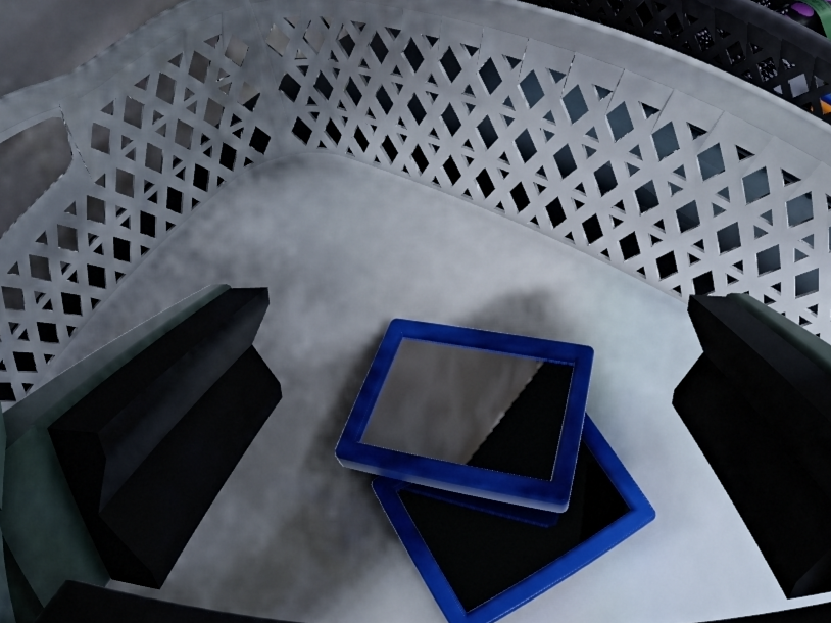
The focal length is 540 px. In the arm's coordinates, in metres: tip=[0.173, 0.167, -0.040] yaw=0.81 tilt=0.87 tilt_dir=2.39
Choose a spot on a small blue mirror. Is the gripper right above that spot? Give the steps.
Small blue mirror: at (424, 396)
Going straight down, the gripper lands at: (477, 381)
Offset right in the picture ≈ -0.013 m
Offset up in the picture ≈ -0.004 m
Picture right, in the arm's axes = (cos(yaw), sin(yaw)) = (cos(0.81), sin(0.81)) = (0.689, 0.724)
Picture up, in the arm's axes = (-sin(yaw), cos(yaw)) = (-0.724, 0.689)
Move = offset right × picture right + offset up × picture up = -0.013 × (0.689, 0.724) + (-0.004) × (-0.724, 0.689) = (-0.006, -0.012) m
Target = tip + move = (0.173, 0.167) + (-0.006, -0.012) = (0.167, 0.155) m
Length of the move = √((-0.006)² + (-0.012)²) = 0.013 m
Lined up (within 0.02 m)? 0.013 < 0.02, so yes
